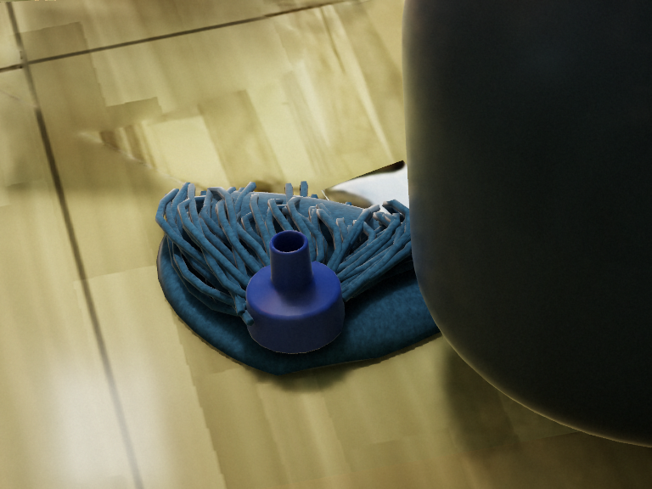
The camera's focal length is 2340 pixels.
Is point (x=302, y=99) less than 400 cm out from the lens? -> yes
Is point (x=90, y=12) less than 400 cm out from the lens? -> yes
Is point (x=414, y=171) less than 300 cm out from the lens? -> yes
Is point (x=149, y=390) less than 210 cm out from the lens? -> yes
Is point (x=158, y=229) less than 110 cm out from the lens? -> no
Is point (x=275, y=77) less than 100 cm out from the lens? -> no
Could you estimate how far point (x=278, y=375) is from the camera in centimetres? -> 157 cm
